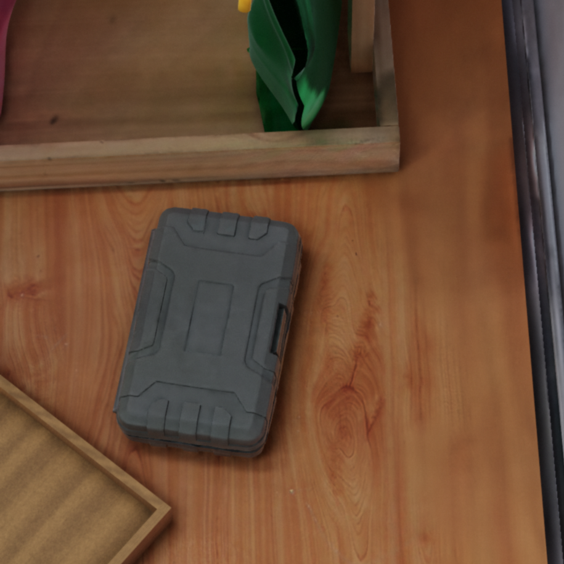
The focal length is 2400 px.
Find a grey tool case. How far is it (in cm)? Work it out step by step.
Position in the image: (223, 389)
Opposite edges: (185, 451), (231, 212)
Span in the image = sqrt((231 - 185)**2 + (451 - 212)**2) = 243 px
Real span ~ 20.3 cm
Depth = focal length * real span / span in the image = 2400 * 20.3 / 243 = 200.5 cm
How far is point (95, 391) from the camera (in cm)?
196.0
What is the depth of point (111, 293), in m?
1.998
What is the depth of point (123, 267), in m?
2.009
